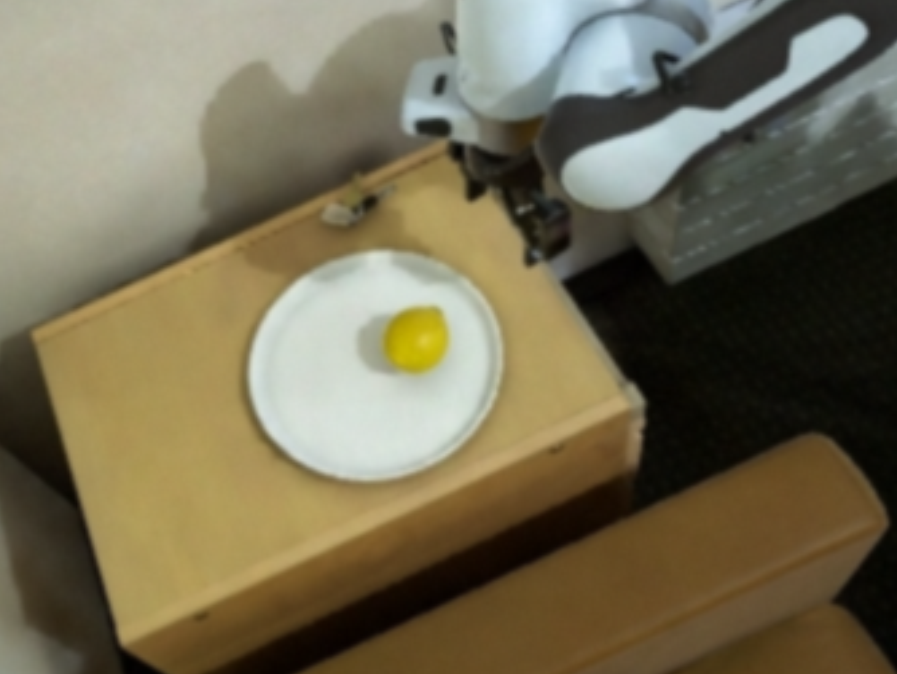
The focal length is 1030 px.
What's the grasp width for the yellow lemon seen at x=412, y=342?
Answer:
Edge to edge, the yellow lemon seen at x=412, y=342 spans 6.5cm.
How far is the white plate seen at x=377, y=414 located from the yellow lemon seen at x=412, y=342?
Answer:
A string stretched from the white plate seen at x=377, y=414 to the yellow lemon seen at x=412, y=342 would measure 8.8cm.
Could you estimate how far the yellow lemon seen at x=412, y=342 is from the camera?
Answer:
From the look of it, the yellow lemon seen at x=412, y=342 is 100.9cm from the camera.
